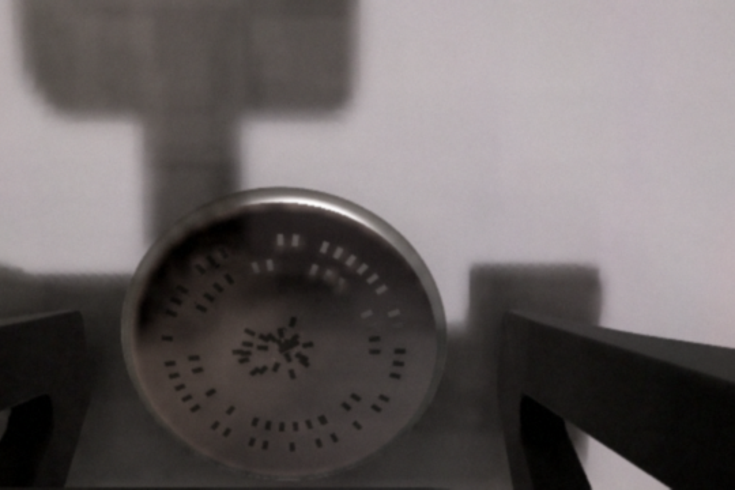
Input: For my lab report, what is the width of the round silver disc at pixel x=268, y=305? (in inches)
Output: 2.0in
